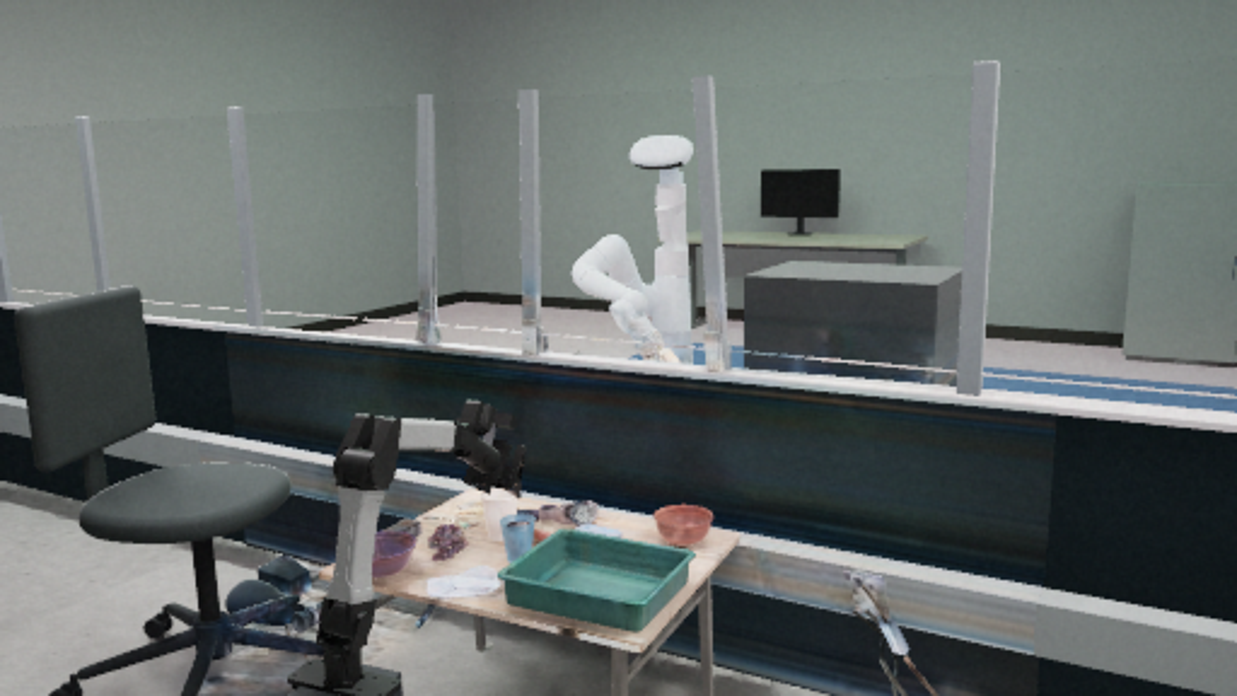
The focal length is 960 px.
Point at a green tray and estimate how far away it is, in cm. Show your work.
Pixel: (600, 581)
Opposite edges: (510, 564), (678, 594)
Apparent span = sqrt((678 - 510)**2 + (594 - 564)**2) = 171 px
Actual span ~ 35.2 cm
Distance from the camera = focal length * actual span / apparent span = 960 * 35.2 / 171 = 197.6 cm
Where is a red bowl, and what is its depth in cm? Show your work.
Pixel: (682, 515)
Opposite edges: (657, 525), (709, 525)
Apparent span = 709 - 657 = 52 px
Actual span ~ 12.1 cm
Distance from the camera = focal length * actual span / apparent span = 960 * 12.1 / 52 = 223.4 cm
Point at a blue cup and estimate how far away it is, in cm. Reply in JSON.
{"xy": [515, 549], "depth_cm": 214.6}
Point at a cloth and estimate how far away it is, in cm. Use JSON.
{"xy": [489, 578], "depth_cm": 208.4}
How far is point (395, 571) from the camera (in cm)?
210.1
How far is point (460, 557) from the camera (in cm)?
221.2
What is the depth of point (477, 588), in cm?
202.6
